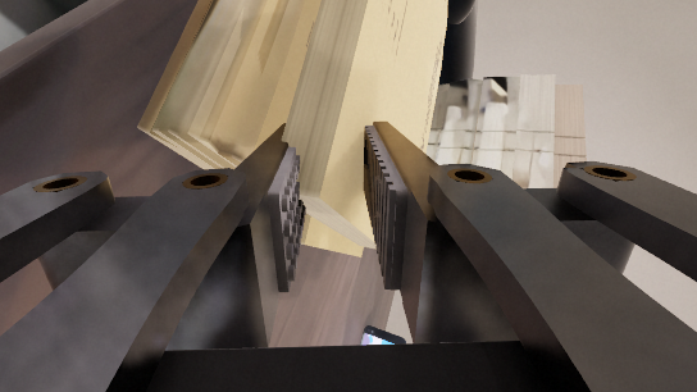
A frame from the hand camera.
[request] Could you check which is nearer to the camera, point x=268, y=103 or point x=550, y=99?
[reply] point x=268, y=103
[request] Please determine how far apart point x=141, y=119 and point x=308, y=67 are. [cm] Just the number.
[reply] 10.1
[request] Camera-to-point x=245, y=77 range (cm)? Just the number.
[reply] 14.7
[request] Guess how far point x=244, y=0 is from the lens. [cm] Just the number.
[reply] 15.8
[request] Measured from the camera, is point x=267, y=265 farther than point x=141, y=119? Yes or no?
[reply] no
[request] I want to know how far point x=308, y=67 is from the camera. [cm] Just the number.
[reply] 8.7
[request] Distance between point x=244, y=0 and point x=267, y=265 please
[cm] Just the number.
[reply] 15.4
